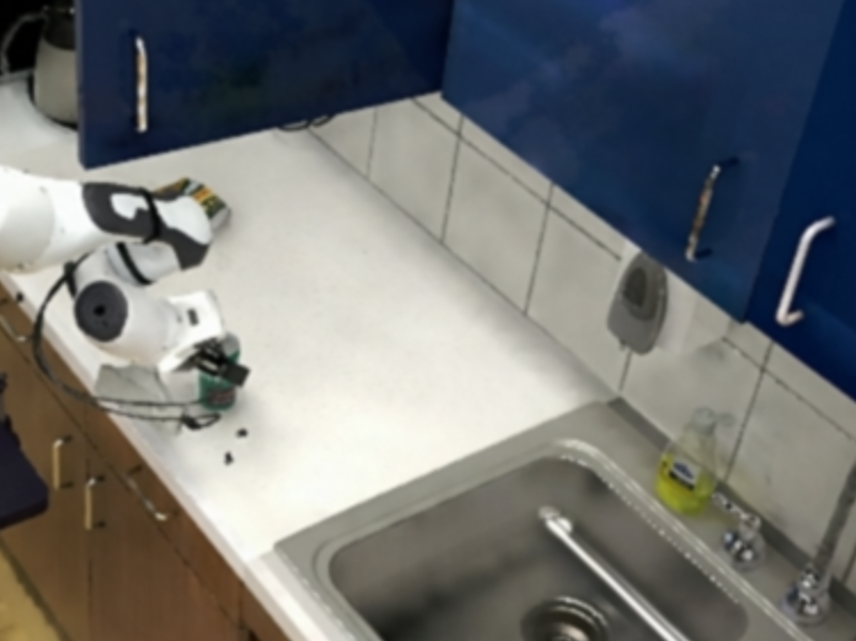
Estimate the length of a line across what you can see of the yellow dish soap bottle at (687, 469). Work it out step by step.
Physical size ≈ 7.3 cm
Opposite edges: (662, 459), (716, 481)
Size in pixels = √((716 − 662)² + (481 − 459)²) = 58 px
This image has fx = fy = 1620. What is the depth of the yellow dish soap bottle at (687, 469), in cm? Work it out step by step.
Distance from the camera = focal length × physical size / size in pixels = 1620 × 7.3 / 58 = 203.9 cm
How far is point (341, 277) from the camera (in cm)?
247.0
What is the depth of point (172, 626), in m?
2.41
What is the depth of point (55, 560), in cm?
281.1
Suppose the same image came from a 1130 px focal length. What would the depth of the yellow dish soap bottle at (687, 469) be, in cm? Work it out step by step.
Distance from the camera = focal length × physical size / size in pixels = 1130 × 7.3 / 58 = 142.2 cm
